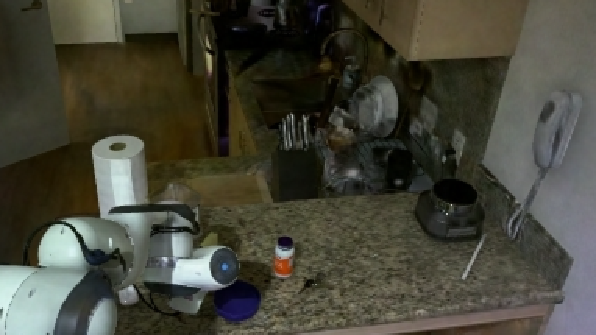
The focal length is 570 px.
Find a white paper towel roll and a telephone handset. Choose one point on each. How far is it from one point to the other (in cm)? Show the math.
White paper towel roll: pixel (117, 156), depth ≈ 145.5 cm
Telephone handset: pixel (545, 137), depth ≈ 141.7 cm
Offset in the image plane ≈ 106.5 cm
Depth offset = 145.5 − 141.7 = 3.8 cm
Straight-line distance = √(offset in the image plane² + depth offset²) = √(106.5² + 3.8²) = 106.6 cm
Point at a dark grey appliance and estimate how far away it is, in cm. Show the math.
Position in the image: (436, 215)
Edges: (413, 211), (484, 211)
Size in the image = 484 − 413 = 71 px
Real size ≈ 19.9 cm
Depth = focal length × real size / size in the image = 570 × 19.9 / 71 = 159.8 cm
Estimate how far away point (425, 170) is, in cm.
217.3
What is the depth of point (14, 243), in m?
3.036
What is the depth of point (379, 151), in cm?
207.7
